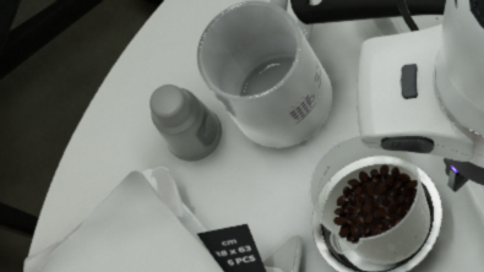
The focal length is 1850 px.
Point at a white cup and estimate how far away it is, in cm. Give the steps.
Pixel: (284, 96)
Edges: (225, 9), (317, 129)
Size in the image = √((317 − 225)² + (129 − 9)²) = 151 px
Real size ≈ 12.1 cm
Distance = focal length × real size / size in the image = 1850 × 12.1 / 151 = 148.2 cm
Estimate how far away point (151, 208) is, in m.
1.39
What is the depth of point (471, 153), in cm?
106.1
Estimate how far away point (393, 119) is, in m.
1.06
